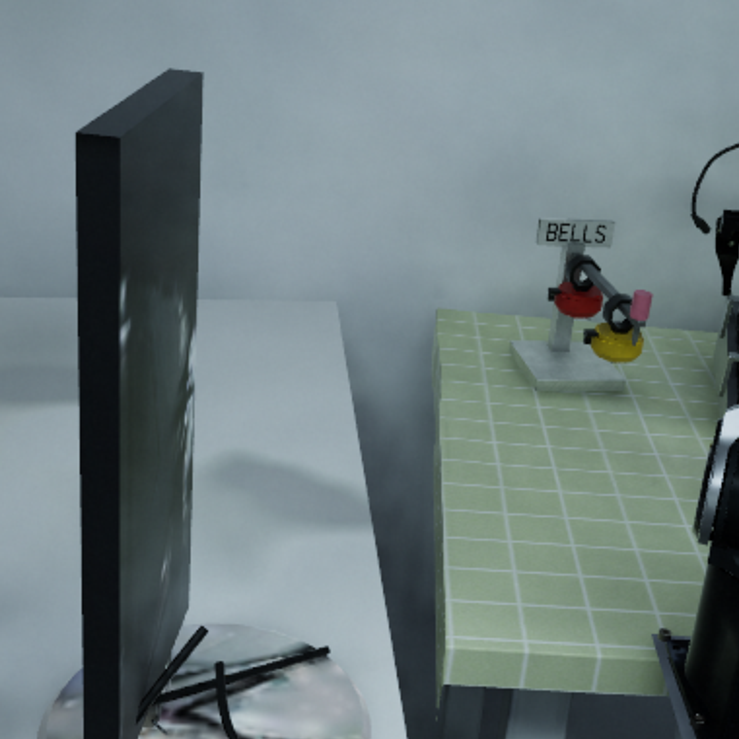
From this vantage point, how far off is the yellow bell located at (x=601, y=343), in cm? Answer in a sentence.
=> The z-distance from the camera to the yellow bell located at (x=601, y=343) is 101.2cm.
How far from the spot at (x=354, y=150) is the spot at (x=636, y=607), in cm? Answer in a sentence.
=> In the real scene, the spot at (x=636, y=607) and the spot at (x=354, y=150) are separated by 61.4cm, point to point.
Between the yellow bell located at (x=601, y=343) and the spot at (x=43, y=360), how far is it, in cm? Answer in a sentence.
=> The real-world distance between the spot at (x=43, y=360) and the yellow bell located at (x=601, y=343) is approximately 50.0cm.
Report the depth value at the bell stand located at (x=553, y=370). Use cm. Answer in a sentence.
=> The distance from the camera to the bell stand located at (x=553, y=370) comes out to 112.9cm.
In this photo, does the spot at (x=354, y=150) lie less than 220cm from the point the shot was taken from? (Y/N)
=> Y
Need depth of the spot at (x=699, y=294) from the camera. Use cm. Answer in a sentence.
=> From the viewpoint of this photo, the spot at (x=699, y=294) is 128.1cm away.
How far is the bell stand located at (x=553, y=370) to the spot at (x=738, y=660), in cm? Answer in a sentence.
=> Measured in 3D, the distance from the bell stand located at (x=553, y=370) to the spot at (x=738, y=660) is 52.2cm.
